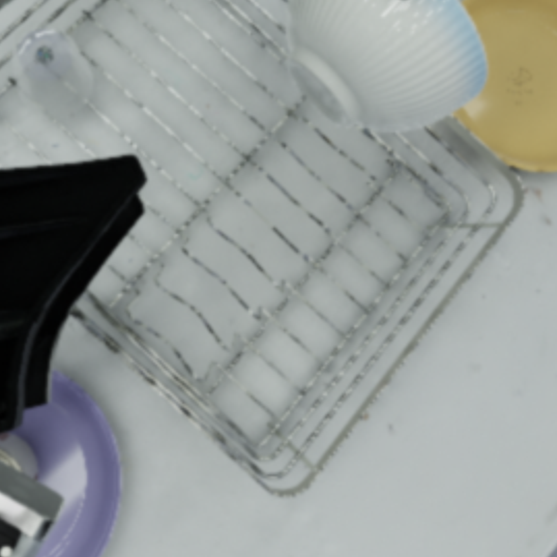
Please determine how far apart the small clear cup at pixel (42, 63) and pixel (1, 276) are.
About 10.0 in apart.
Please determine how far apart pixel (402, 475) and pixel (433, 40) are.
About 16.1 in apart.
Please determine how far apart pixel (19, 150) and pixel (464, 533) are.
About 20.1 in apart.
Please determine how far apart pixel (102, 355) and pixel (54, 404) are.
About 2.1 in apart.
Does pixel (402, 475) lie beyond 30 in of the camera?
nope
I'm trying to figure out if the small clear cup at pixel (42, 63) or pixel (102, 355) is closer to the camera. Which?
Looks like the small clear cup at pixel (42, 63).
